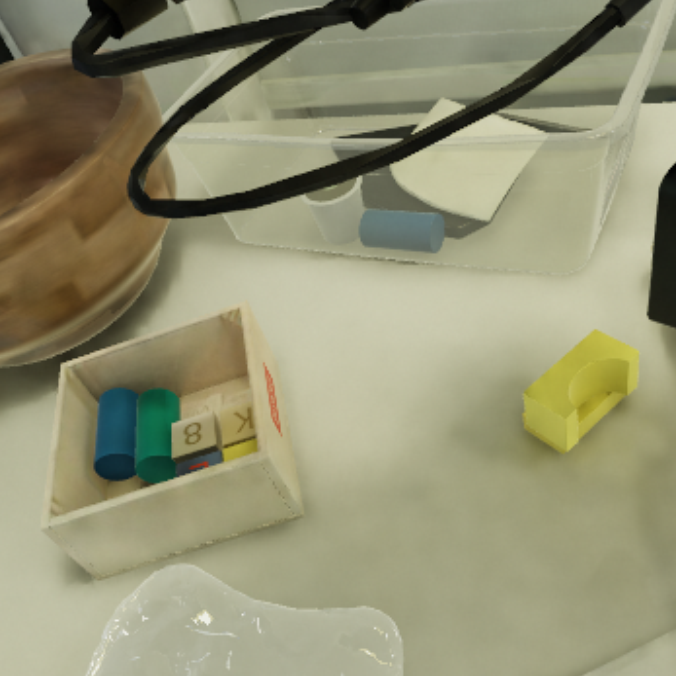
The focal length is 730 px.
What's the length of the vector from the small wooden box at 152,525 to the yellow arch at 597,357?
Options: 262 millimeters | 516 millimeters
262 millimeters
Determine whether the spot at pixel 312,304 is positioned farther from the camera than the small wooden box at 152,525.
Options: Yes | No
Yes
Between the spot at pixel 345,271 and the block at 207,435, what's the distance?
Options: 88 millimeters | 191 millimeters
191 millimeters
